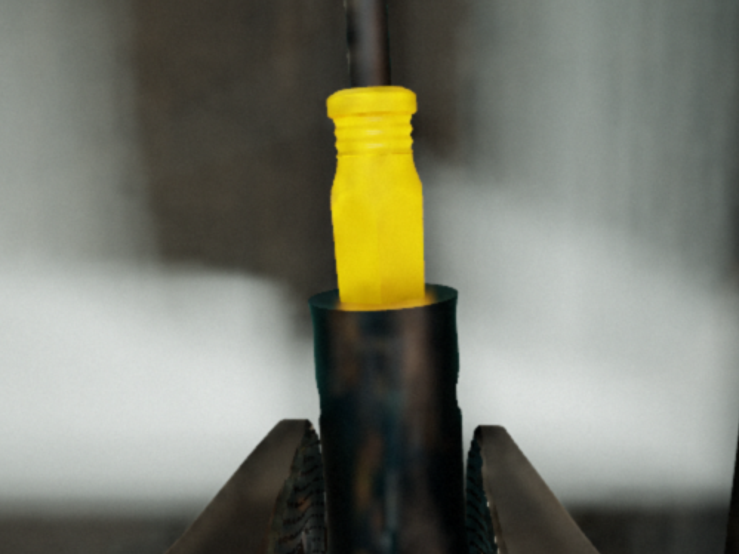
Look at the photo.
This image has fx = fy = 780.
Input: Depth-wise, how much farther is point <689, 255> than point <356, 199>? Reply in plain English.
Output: Estimated 32 mm.
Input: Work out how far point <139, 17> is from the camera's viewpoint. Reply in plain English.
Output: 112 mm, roughly.
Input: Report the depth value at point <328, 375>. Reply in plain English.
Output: Around 90 mm.
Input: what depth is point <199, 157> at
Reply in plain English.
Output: 118 mm.
